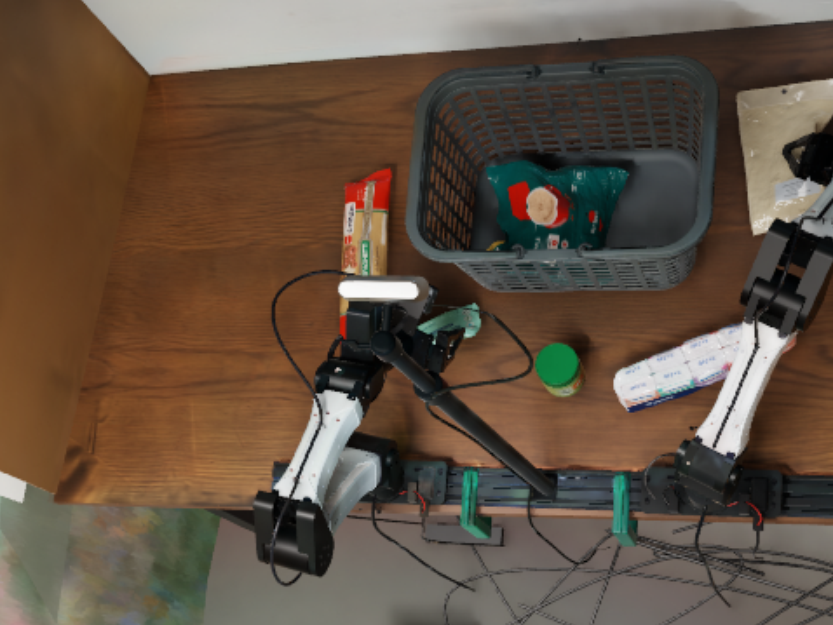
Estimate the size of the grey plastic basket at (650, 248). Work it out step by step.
True size ≈ 43.6 cm
Edges: (409, 176), (715, 171)
Size in the image = √((715 - 409)² + (176 - 171)²) = 306 px
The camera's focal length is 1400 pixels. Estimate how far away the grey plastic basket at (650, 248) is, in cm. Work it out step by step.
Depth = focal length · true size / size in the image = 1400 · 43.6 / 306 = 199.5 cm
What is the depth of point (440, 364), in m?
2.11
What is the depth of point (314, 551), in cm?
188.6
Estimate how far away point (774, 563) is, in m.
2.75
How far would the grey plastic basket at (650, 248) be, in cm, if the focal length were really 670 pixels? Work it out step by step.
Depth = focal length · true size / size in the image = 670 · 43.6 / 306 = 95.5 cm
